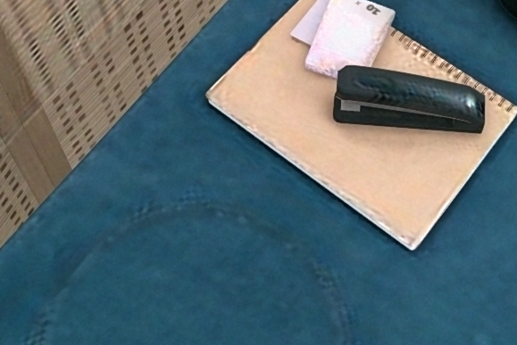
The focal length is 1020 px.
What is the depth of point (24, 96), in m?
1.131
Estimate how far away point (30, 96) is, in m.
1.142
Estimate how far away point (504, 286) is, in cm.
77.7
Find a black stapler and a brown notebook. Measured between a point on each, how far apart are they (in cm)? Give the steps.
Black stapler: pixel (400, 99), depth ≈ 79.4 cm
Brown notebook: pixel (381, 164), depth ≈ 81.6 cm
Offset across the image ≈ 5.3 cm
Depth offset = 81.6 - 79.4 = 2.2 cm
Total distance = sqrt(offset across the image^2 + depth offset^2) = sqrt(5.3^2 + 2.2^2) = 5.7 cm
